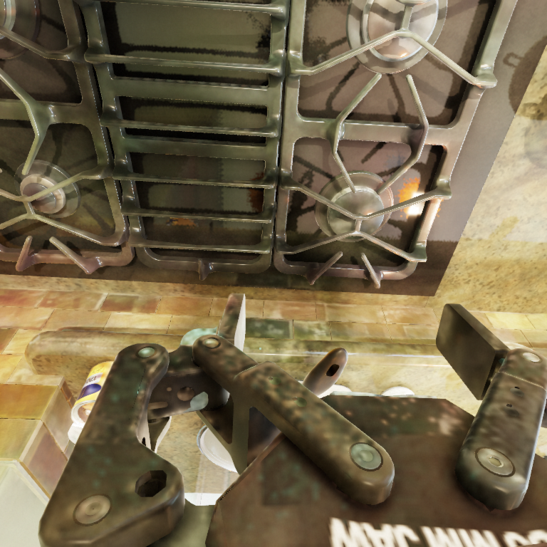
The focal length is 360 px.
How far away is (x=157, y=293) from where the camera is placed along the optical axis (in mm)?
642

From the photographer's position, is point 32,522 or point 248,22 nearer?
point 248,22

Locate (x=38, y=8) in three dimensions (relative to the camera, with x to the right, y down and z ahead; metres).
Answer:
(-0.252, -0.285, 0.383)

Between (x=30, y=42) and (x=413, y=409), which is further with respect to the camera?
(x=30, y=42)

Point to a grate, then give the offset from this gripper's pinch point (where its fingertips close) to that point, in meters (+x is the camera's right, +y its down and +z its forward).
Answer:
(97,50), offset (-0.216, -0.250, 0.204)

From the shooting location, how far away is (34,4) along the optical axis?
37.7 centimetres

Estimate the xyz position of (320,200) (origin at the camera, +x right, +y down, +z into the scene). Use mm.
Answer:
(61, -93, 456)

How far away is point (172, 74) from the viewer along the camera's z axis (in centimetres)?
42.1

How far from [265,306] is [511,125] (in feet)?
1.445

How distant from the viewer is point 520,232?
553 millimetres

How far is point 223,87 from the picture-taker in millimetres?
405

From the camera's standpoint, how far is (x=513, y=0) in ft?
1.159

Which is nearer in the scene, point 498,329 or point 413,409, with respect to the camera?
point 413,409

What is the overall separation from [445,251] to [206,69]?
1.432 feet

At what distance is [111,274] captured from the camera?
0.609 metres

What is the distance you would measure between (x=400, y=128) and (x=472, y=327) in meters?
0.364

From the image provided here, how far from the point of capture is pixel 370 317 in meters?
0.628

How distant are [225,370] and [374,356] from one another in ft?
1.406
